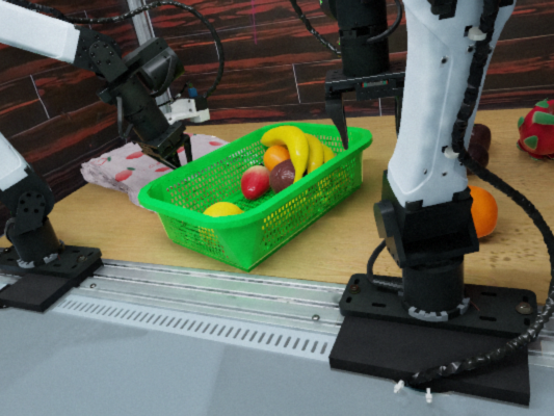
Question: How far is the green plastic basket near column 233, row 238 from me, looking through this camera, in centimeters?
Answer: approx. 62.2 cm

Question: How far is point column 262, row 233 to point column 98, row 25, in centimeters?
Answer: approx. 91.7 cm

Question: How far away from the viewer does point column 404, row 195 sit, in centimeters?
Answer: approx. 41.7 cm

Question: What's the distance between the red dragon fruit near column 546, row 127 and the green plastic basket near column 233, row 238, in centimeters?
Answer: approx. 54.5 cm

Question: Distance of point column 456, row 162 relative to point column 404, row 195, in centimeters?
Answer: approx. 5.3 cm

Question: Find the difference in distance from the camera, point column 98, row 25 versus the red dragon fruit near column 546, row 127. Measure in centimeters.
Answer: approx. 48.6 cm

